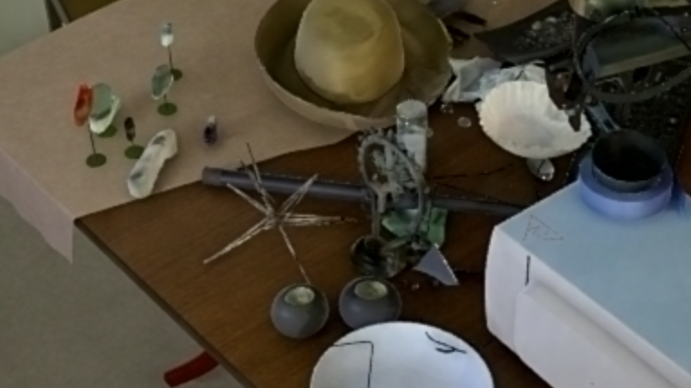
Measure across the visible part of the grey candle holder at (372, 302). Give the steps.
Actual span ~ 7.8 cm
Opposite edges: (339, 307), (398, 295)
Span in the image = sqrt((398 - 339)**2 + (307 - 295)**2) = 60 px
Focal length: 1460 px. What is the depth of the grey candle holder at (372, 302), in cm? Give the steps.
Distance = focal length * actual span / span in the image = 1460 * 7.8 / 60 = 189.8 cm
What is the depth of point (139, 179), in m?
2.12
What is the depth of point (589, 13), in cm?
163.9
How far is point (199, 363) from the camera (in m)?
2.82
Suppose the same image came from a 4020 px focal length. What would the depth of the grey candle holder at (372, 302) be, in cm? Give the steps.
Distance = focal length * actual span / span in the image = 4020 * 7.8 / 60 = 522.6 cm
